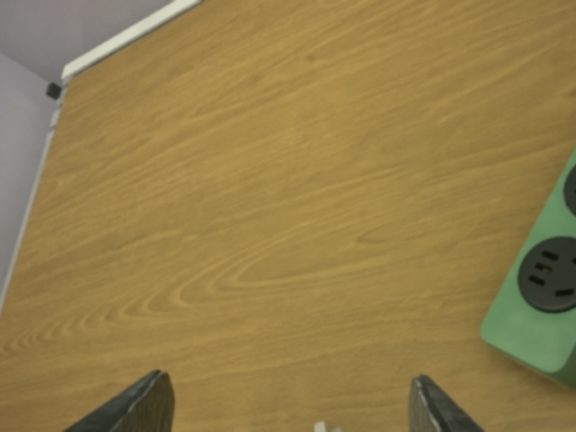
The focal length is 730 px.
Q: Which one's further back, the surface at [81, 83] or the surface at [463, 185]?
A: The surface at [81, 83]
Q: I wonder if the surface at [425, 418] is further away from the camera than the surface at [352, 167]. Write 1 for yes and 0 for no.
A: 0
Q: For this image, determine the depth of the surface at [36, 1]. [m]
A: 0.763 m
